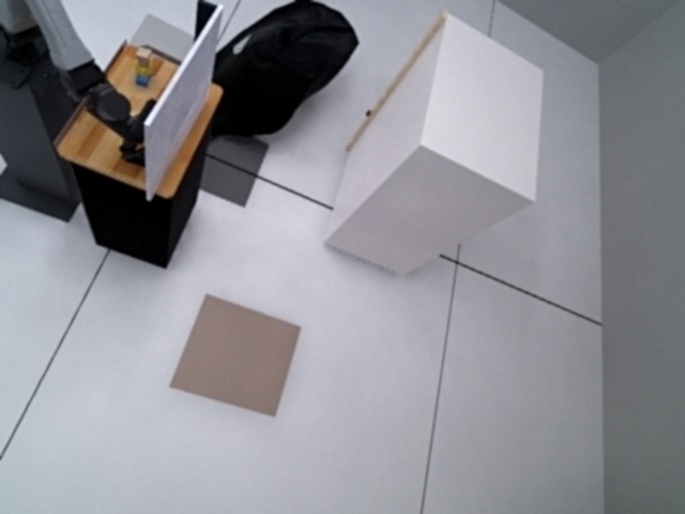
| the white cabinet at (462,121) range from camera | 1.43 m |
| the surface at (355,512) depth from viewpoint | 1.81 m |
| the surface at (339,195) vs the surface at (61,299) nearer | the surface at (61,299) |
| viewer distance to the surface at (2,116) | 1.27 m |
